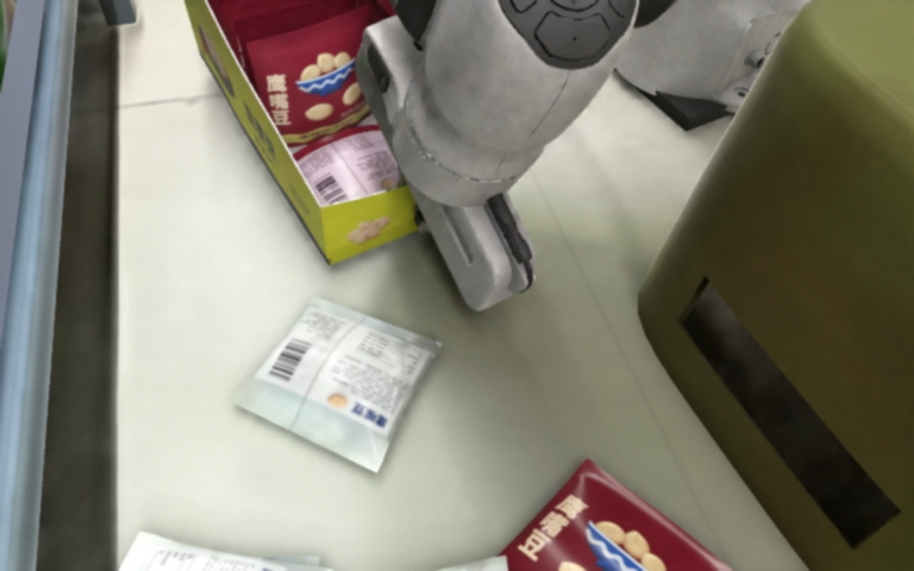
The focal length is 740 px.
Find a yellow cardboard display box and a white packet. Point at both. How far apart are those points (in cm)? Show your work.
Yellow cardboard display box: at (392, 209), depth ≈ 55.9 cm
White packet: at (315, 365), depth ≈ 50.8 cm
Difference across the image ≈ 12.2 cm
Depth difference = 55.9 - 50.8 = 5.1 cm
Distance = √(difference across the image² + depth difference²) = √(12.2² + 5.1²) = 13.2 cm
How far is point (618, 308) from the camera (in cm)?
57.6
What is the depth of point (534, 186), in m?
0.66
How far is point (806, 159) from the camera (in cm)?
38.1
